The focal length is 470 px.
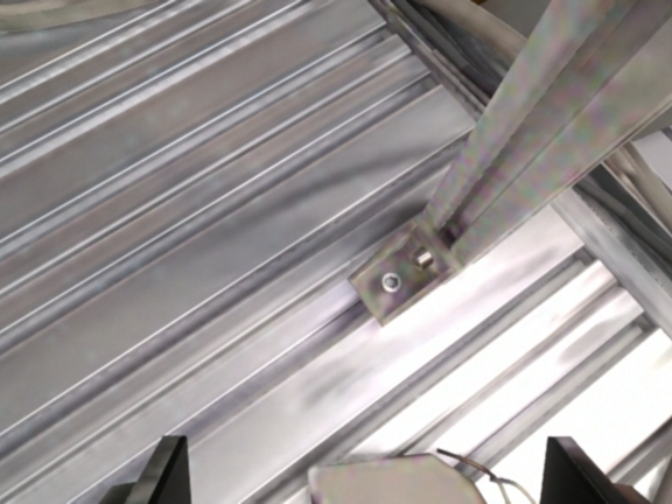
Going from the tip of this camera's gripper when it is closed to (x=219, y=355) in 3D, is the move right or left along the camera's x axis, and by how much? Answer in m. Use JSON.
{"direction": "left", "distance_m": 0.059}

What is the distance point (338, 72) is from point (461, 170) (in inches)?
5.20

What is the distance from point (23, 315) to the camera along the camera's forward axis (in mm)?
210

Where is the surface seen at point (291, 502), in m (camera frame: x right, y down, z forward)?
(-0.019, 0.103, 0.194)

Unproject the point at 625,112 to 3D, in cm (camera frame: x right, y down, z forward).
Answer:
(5.6, -2.7, 9.3)

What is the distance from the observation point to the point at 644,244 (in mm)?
238

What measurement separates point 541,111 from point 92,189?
0.205 m

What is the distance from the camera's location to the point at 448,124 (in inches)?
9.90

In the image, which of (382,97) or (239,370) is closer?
(239,370)

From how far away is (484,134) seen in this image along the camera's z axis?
0.133m

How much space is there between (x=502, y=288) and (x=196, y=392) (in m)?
0.148

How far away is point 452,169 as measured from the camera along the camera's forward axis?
0.519 feet

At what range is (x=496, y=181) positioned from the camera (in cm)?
15.6

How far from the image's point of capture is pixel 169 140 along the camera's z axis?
240mm

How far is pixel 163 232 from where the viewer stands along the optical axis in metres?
0.226

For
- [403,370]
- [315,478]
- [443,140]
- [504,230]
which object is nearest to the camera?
[504,230]

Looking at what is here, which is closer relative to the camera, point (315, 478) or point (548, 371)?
point (315, 478)

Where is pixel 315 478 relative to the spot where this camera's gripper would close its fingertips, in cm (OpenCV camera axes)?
(-1.4, 4.8, 8.5)

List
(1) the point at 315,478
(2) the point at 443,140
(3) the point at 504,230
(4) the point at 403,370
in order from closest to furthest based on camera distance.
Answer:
1. (3) the point at 504,230
2. (1) the point at 315,478
3. (4) the point at 403,370
4. (2) the point at 443,140

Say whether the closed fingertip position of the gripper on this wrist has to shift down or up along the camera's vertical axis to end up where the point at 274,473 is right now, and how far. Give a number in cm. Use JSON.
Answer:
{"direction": "down", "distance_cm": 4.9}

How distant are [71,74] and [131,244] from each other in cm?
10.5

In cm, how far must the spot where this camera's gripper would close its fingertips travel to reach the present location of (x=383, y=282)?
11.2

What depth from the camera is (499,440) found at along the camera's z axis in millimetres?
217

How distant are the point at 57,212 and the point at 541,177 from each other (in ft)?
0.711

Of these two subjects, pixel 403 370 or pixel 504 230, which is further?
pixel 403 370

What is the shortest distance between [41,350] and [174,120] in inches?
5.02

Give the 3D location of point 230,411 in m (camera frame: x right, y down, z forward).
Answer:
(-0.048, 0.073, 0.214)
